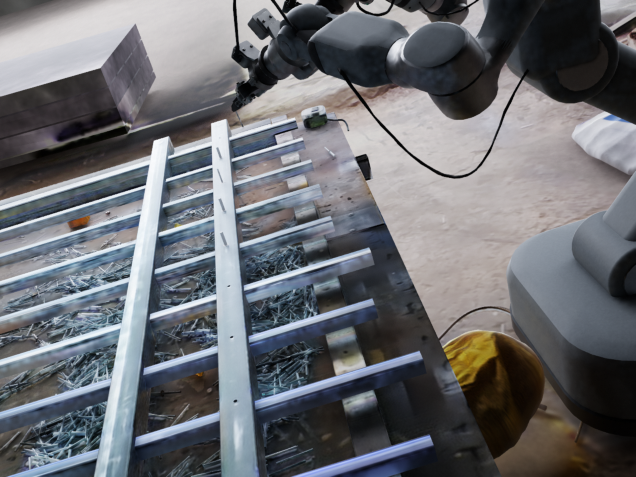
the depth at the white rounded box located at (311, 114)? 1.70 meters
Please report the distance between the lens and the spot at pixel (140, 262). 1.16 meters
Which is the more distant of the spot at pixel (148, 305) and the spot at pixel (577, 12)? The spot at pixel (577, 12)
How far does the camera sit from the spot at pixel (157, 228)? 1.26 meters
